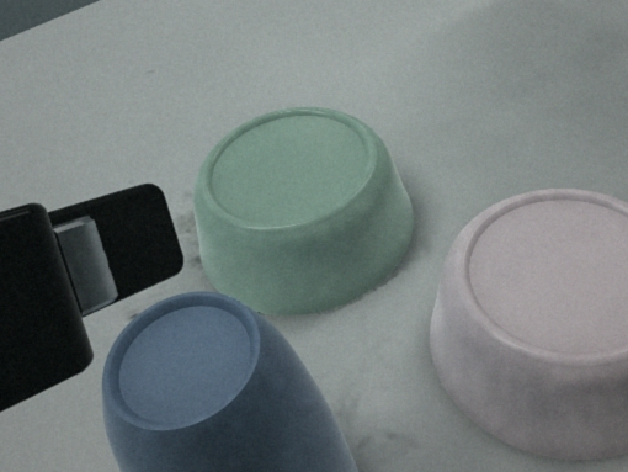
Relative to the camera, the pink bowl @ (x=554, y=375) sits at a depth of 260mm.
The 3D distance between the green bowl @ (x=297, y=201) and pixel (x=592, y=446) comes to 163mm.
The camera is separated from the green bowl @ (x=297, y=201) by 341mm.
Of pixel (x=257, y=163) and pixel (x=366, y=69), the one farther from the camera is pixel (x=366, y=69).
Between pixel (x=153, y=224) and pixel (x=543, y=169), the one that lies farther from the camera is pixel (x=543, y=169).
